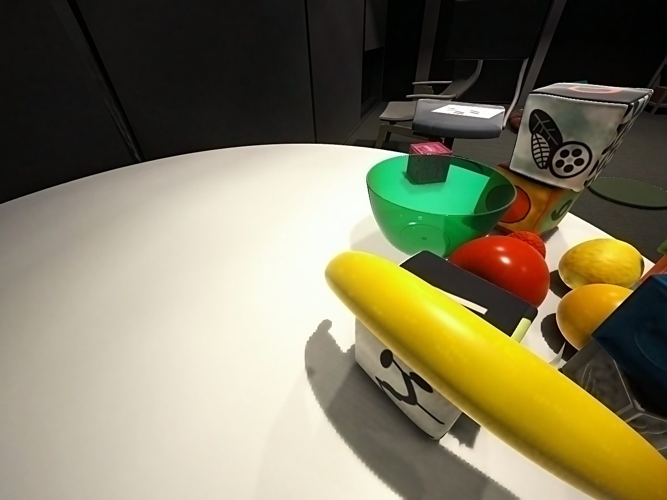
the chair at pixel (459,123) depth from viewpoint (inches)	51.9
the box at pixel (566,154) → the banana at pixel (609,470) length (inches)	10.7
estimated depth of the banana at pixel (609,470) (inches)	3.3
distance camera to the box at pixel (566,154) (inches)	9.9
